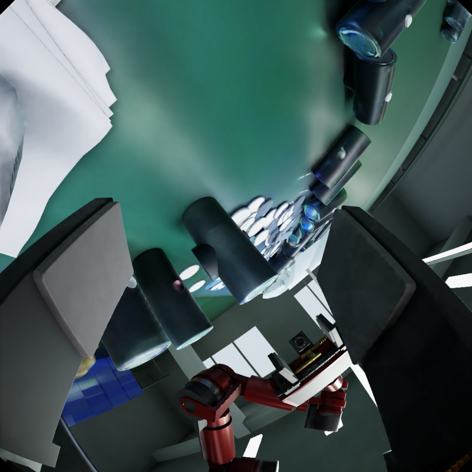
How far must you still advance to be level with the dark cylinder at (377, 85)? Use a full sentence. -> The approach depth from the fingertips to the dark cylinder at (377, 85) is about 15.7 centimeters.
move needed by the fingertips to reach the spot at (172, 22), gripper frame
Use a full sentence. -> My fingers reach the spot at (172, 22) once I move 3.0 centimeters to the left, 9.9 centimeters up and 6.7 centimeters forward.
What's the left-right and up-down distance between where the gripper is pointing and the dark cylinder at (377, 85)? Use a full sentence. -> To center the dark cylinder at (377, 85) on the tool axis, the gripper moves 15.4 centimeters to the right and 9.5 centimeters up.
